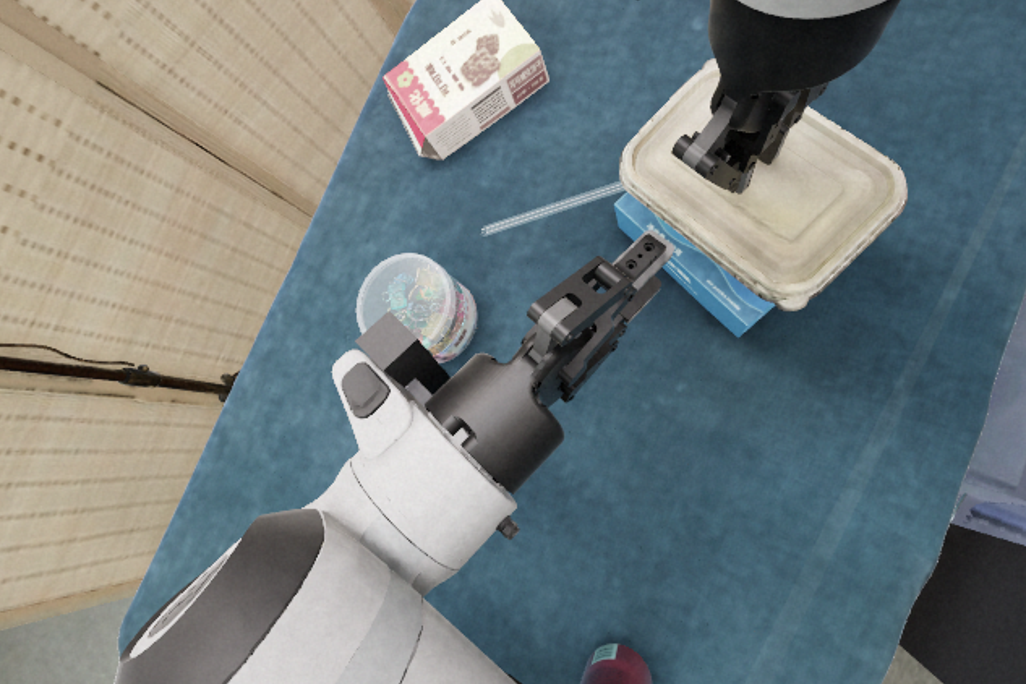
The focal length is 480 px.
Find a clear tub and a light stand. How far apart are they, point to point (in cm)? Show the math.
Clear tub: pixel (461, 337), depth ~ 48.0 cm
Light stand: pixel (36, 367), depth ~ 68.5 cm
Offset in the image plane ~ 63.5 cm
Depth offset = 68.5 - 48.0 = 20.5 cm
Straight-line distance = sqrt(offset in the image plane**2 + depth offset**2) = sqrt(63.5**2 + 20.5**2) = 66.7 cm
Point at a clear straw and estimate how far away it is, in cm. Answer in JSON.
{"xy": [602, 193], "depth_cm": 48.9}
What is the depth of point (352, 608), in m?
0.164
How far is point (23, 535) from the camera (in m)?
0.891
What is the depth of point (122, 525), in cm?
105.1
